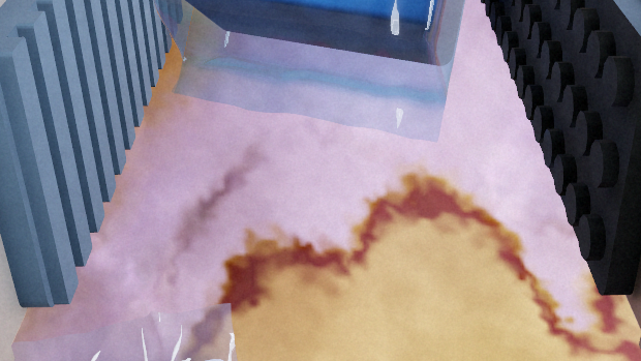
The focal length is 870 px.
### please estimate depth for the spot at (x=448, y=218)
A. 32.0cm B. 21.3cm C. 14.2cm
C

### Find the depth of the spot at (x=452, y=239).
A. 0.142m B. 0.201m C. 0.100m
A

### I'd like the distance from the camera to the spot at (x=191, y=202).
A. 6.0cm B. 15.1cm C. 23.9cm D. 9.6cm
B

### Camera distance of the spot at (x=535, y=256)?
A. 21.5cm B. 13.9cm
B

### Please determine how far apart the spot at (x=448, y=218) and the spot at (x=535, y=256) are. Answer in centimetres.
1.5cm

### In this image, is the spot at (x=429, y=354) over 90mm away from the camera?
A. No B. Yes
B

